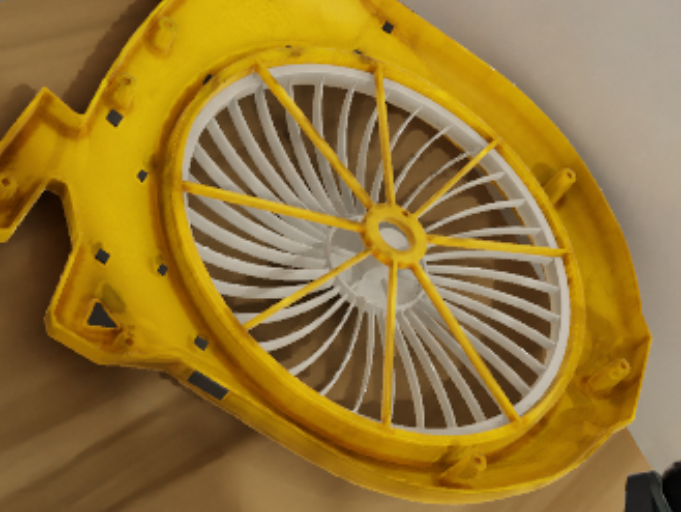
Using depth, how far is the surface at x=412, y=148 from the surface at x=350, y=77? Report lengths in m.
0.052 m
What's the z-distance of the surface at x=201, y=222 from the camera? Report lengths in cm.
53.2 cm
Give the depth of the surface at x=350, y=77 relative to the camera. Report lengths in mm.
606 mm
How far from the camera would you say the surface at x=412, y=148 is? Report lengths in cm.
63.8 cm
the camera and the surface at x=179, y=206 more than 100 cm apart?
no
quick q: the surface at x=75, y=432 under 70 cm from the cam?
yes
